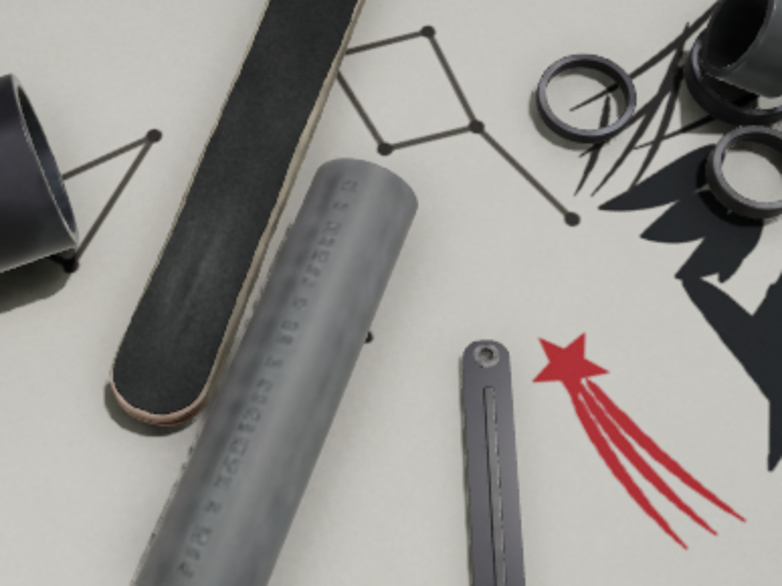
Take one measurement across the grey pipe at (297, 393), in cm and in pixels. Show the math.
Actual size ≈ 2.1 cm
Edge pixels: (230, 366), (337, 409)
Size in the image = √((337 − 230)² + (409 − 366)²) = 115 px
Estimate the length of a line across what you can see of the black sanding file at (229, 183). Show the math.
Actual size ≈ 2.1 cm
Edge pixels: (194, 168), (284, 207)
Size in the image = √((284 − 194)² + (207 − 168)²) = 98 px
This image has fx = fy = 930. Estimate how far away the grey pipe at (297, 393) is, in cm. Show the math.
Depth = focal length × actual size ÷ size in the image = 930 × 2.1 ÷ 115 = 17.0 cm
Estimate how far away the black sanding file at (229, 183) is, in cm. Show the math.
Depth = focal length × actual size ÷ size in the image = 930 × 2.1 ÷ 98 = 19.9 cm
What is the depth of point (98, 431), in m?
0.184
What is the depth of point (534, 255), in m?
0.196
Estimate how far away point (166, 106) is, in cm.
20.8
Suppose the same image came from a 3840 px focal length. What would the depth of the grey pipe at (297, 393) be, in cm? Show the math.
Depth = focal length × actual size ÷ size in the image = 3840 × 2.1 ÷ 115 = 70.1 cm
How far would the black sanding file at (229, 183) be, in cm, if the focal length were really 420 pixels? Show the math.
Depth = focal length × actual size ÷ size in the image = 420 × 2.1 ÷ 98 = 9.0 cm
